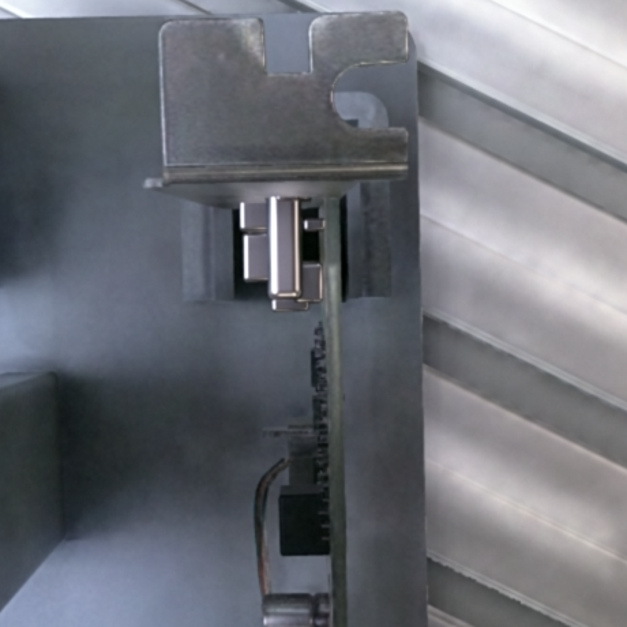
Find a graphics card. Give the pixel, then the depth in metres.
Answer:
[267, 135], 0.096 metres

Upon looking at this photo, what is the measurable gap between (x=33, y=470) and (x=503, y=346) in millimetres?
88

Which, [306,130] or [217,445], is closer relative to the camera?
[306,130]

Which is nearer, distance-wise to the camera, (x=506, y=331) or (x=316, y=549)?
(x=316, y=549)

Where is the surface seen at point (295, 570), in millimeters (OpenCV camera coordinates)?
(-3, 45, 216)

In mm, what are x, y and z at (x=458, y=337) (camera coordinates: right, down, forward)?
(27, 4, 229)

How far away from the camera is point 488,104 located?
0.228 m

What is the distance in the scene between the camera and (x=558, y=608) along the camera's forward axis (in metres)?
0.224

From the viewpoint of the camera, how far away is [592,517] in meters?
0.224

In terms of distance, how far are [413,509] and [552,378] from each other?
0.037m

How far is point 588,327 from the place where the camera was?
8.80 inches

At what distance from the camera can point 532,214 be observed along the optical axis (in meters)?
0.223

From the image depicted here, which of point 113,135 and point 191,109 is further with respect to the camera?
point 113,135

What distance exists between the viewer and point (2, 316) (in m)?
0.213

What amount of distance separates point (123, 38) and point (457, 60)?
6.0cm

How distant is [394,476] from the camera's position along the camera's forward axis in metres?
0.217

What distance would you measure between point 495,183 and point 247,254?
0.075m

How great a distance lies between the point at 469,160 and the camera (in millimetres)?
222
